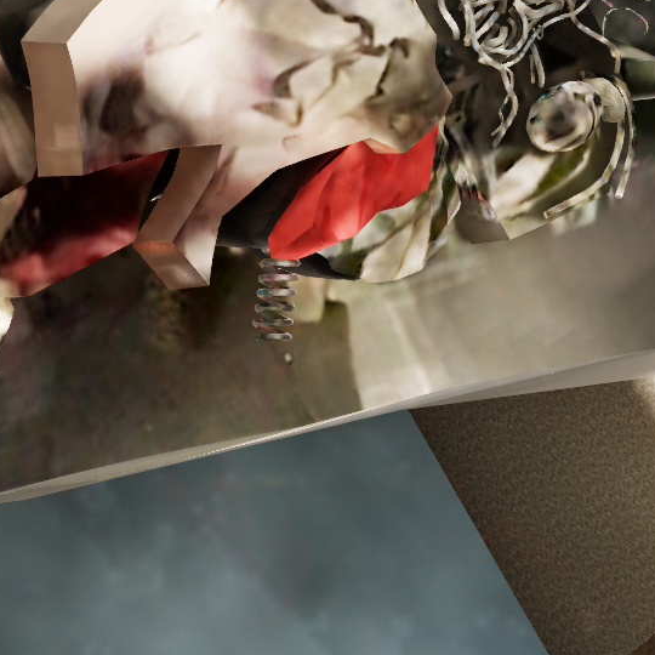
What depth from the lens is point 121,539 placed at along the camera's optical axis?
2992mm

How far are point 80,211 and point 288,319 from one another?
19.8 cm

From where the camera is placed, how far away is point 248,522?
3.067 m

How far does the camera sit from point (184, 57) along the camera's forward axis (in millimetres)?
2399

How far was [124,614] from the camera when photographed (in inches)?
116.26

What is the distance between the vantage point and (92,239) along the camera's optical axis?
8.112ft

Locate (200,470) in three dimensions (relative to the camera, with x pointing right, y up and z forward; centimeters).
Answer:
(-11.1, -12.5, 307.1)

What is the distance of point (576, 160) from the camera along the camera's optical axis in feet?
9.184

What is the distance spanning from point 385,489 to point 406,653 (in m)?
0.165

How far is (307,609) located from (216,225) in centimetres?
67.3

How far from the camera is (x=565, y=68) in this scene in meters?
2.766

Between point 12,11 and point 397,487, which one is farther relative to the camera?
point 397,487

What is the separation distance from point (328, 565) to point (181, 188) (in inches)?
27.79

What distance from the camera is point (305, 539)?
10.128ft

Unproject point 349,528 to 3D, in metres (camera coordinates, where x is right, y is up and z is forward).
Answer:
(0.020, -0.179, 3.118)

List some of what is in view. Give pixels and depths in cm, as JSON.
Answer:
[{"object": "rounded metal scrap", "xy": [571, 121], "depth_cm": 273.6}, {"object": "red cloth", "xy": [339, 192], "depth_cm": 243.8}]

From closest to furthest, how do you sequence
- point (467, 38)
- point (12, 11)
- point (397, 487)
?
point (12, 11), point (467, 38), point (397, 487)

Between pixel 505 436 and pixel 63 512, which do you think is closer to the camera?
pixel 63 512
